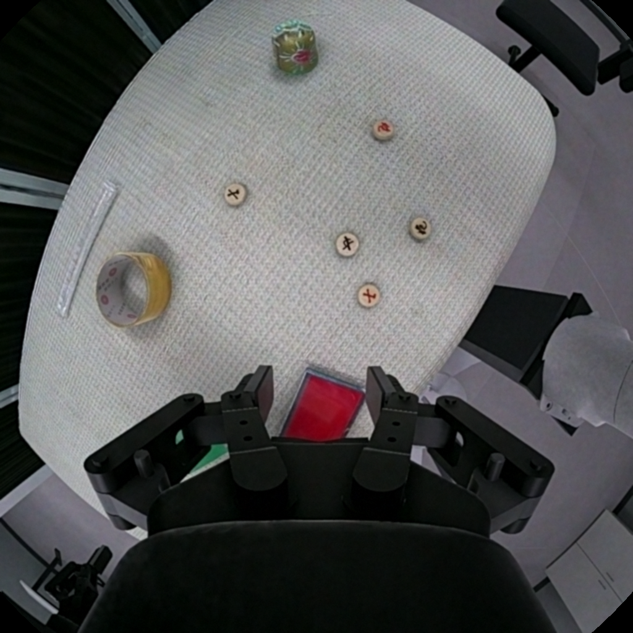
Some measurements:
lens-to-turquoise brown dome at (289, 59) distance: 24.8 cm
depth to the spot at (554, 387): 30.4 cm
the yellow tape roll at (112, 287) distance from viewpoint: 30.9 cm
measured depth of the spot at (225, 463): 7.0 cm
